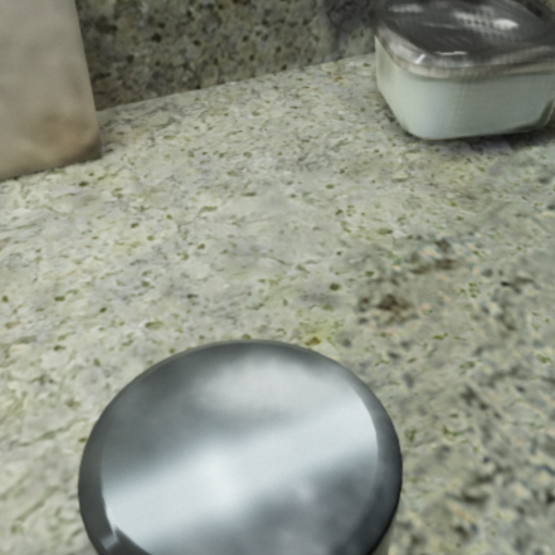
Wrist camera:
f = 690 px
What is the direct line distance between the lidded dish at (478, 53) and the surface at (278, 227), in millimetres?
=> 176
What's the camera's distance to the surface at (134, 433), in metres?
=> 0.145
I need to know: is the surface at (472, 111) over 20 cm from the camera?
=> Yep.
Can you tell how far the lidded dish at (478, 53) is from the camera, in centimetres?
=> 44.5
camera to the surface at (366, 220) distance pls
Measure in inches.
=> 16.7
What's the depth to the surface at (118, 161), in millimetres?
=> 482
